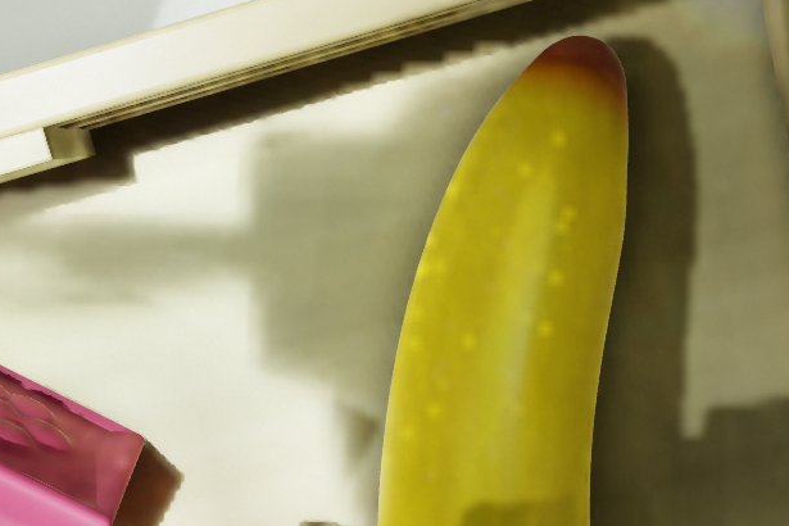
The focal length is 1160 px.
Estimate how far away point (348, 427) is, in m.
0.228
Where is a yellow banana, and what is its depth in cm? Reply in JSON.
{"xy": [472, 453], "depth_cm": 19.7}
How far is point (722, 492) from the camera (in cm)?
23.0
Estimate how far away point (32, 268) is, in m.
0.223
